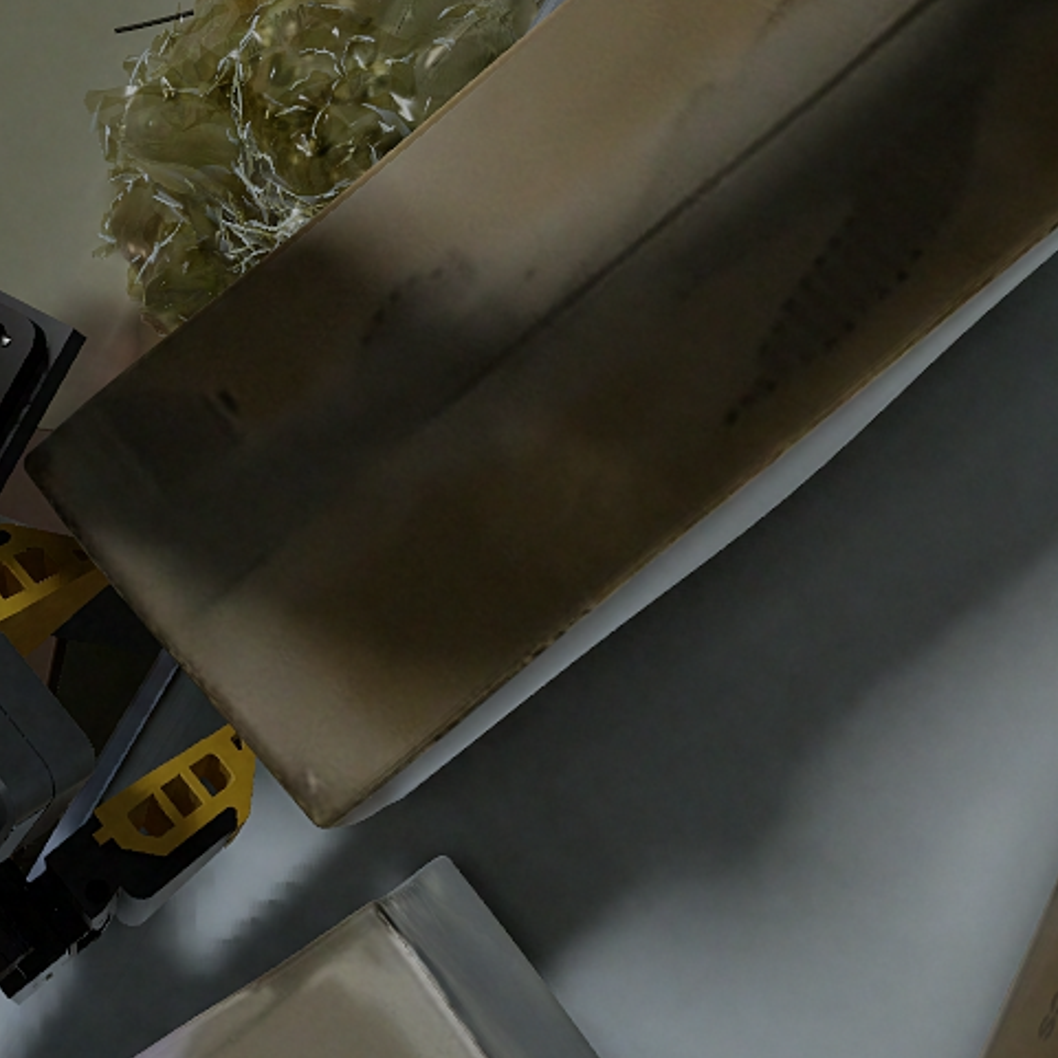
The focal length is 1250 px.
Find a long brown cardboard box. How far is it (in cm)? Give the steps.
Pixel: (317, 445)
Endpoints: (490, 66), (824, 463)
Apparent size = sqrt((824 - 490)^2 + (463 - 66)^2) = 519 px
Real size: about 14.2 cm
Distance = focal length * real size / apparent size = 1250 * 14.2 / 519 = 34.2 cm
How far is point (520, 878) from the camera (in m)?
0.424
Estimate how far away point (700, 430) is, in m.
0.311
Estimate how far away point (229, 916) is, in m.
0.437
